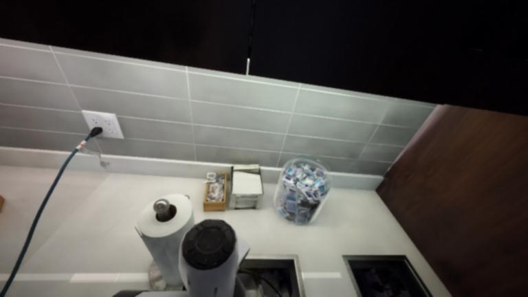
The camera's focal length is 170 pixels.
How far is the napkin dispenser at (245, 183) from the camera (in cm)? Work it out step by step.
Actual size ≈ 12.4 cm
Opposite edges: (233, 183), (261, 183)
Size in pixels = 261 - 233 = 28 px
Depth = focal length * actual size / size in pixels = 170 * 12.4 / 28 = 75.3 cm
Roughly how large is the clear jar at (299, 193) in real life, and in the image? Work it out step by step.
Actual size ≈ 30.4 cm
Opposite edges: (285, 221), (317, 158)
Size in pixels = sqrt((317 - 285)^2 + (221 - 158)^2) = 71 px
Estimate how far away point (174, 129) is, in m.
0.73
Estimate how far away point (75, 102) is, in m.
0.64
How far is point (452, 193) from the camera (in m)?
0.65
